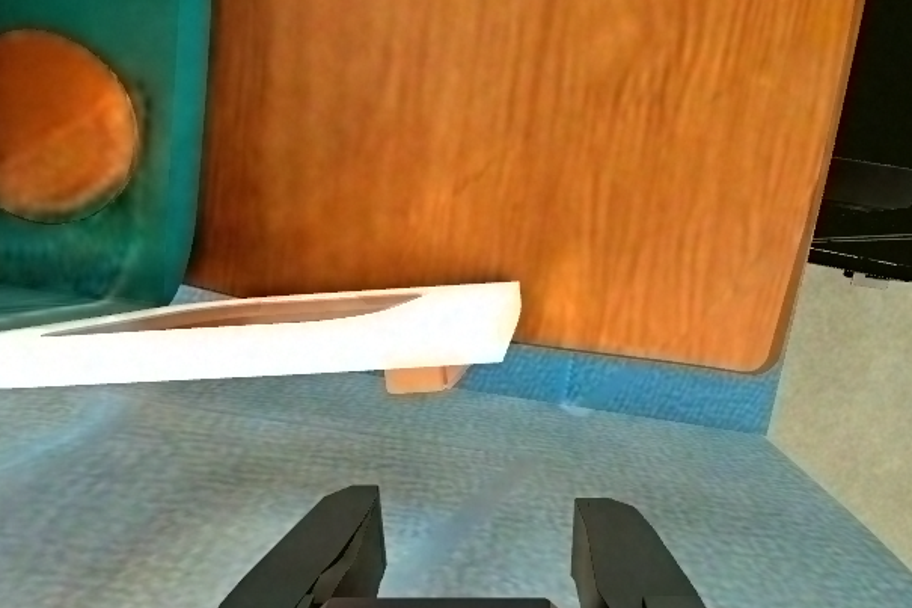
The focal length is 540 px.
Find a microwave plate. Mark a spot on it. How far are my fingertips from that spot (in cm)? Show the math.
Where the fingertips would meet: pixel (479, 528), depth ≈ 13.6 cm
Microwave plate: pixel (64, 127), depth ≈ 23.8 cm
Ahead = object depth − fingertip depth = 23.8 − 13.6 = 10.2 cm
Right of the fingertips ≈ -18.8 cm
Down from the fingertips ≈ -13.9 cm
Distance = √(ahead² + right² + down²) = √(10.2² + (-18.8)² + (-13.9)²) = 25.5 cm
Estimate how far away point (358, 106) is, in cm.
26.7
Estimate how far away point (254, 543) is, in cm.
25.3
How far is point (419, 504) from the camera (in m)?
0.299
